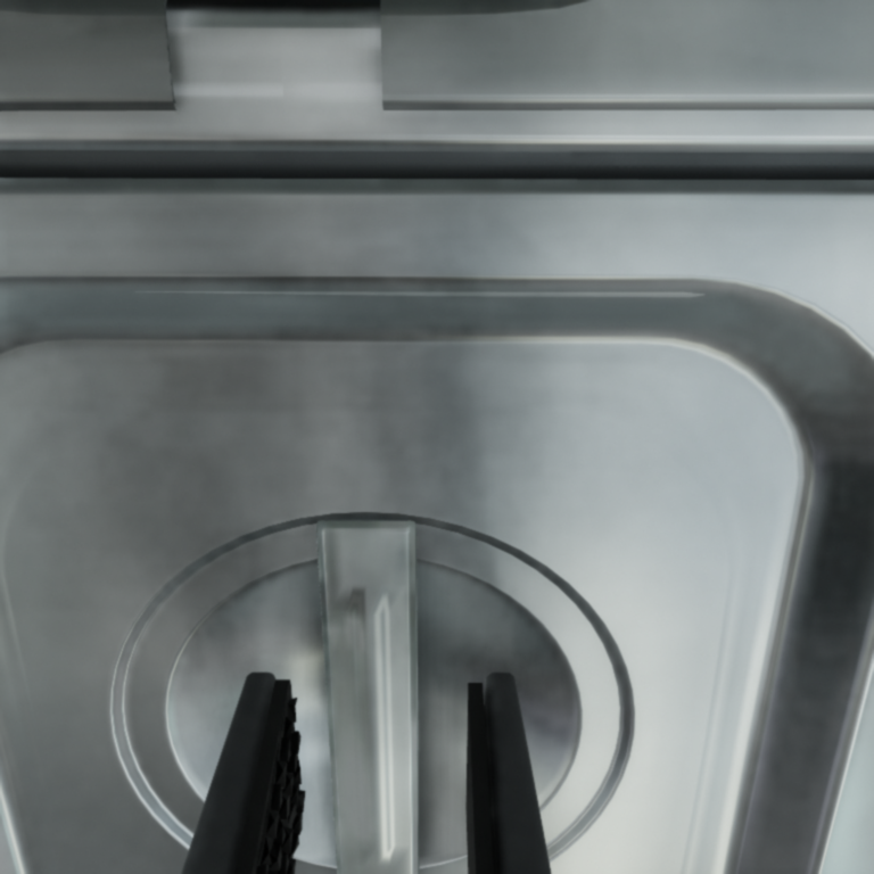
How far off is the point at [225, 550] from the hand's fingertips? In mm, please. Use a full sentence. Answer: From the fingertips, the distance to the point at [225, 550] comes to 37mm.
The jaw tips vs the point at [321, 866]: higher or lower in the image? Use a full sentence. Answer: The jaw tips are higher in the image.
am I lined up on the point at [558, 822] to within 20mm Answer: No.
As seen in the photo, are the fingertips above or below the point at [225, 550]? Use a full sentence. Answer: The fingertips appear below the point at [225, 550] in the photo.
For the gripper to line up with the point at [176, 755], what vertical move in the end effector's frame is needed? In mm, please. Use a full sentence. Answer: Viewed through the wrist-mounted camera, the point at [176, 755] is displaced vertically from the gripper's boresight by 9mm down.
